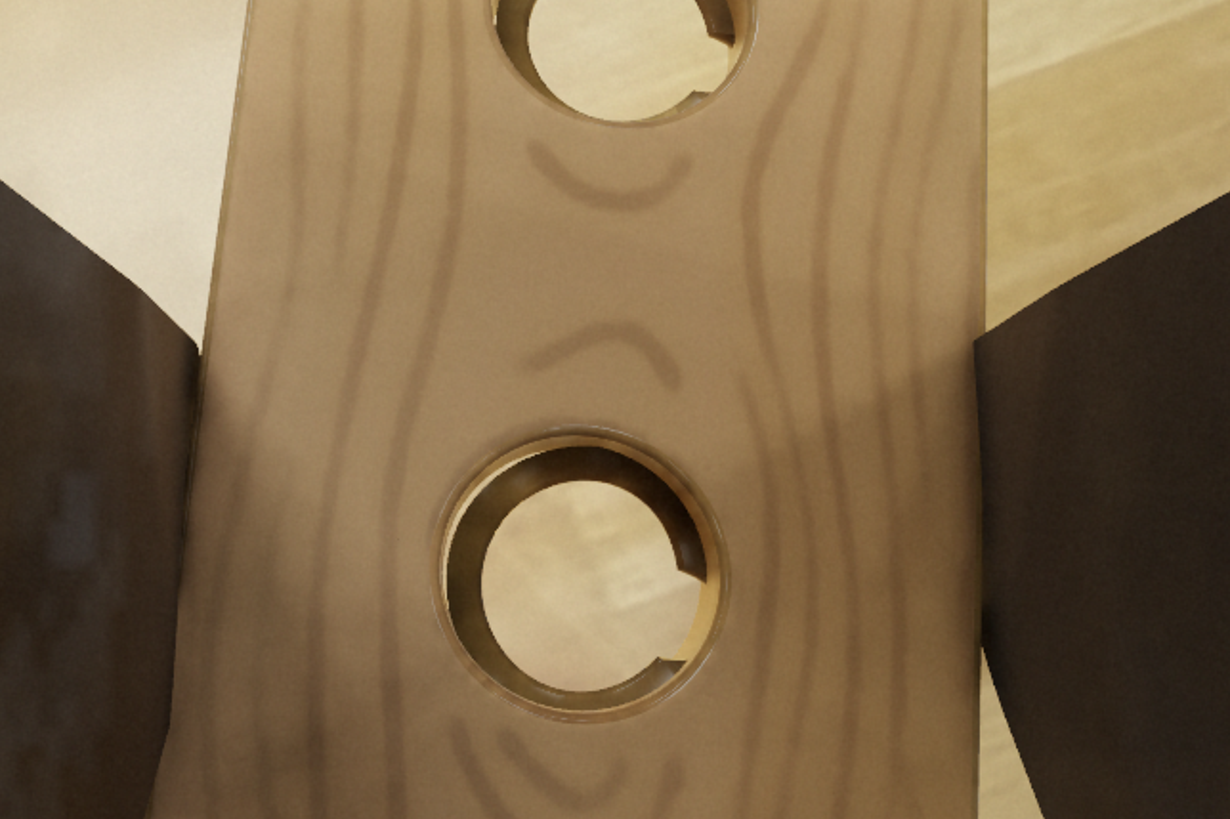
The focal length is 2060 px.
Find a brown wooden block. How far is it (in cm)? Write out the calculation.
Position in the image: (805, 472)
Edge pixels: (210, 278), (973, 356)
Apparent size = √((973 − 210)² + (356 − 278)²) = 767 px
Real size ≈ 4.0 cm
Depth = focal length × real size / apparent size = 2060 × 4.0 / 767 = 10.7 cm
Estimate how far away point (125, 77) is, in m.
0.328
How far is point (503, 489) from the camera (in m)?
0.109
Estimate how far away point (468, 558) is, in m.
0.107
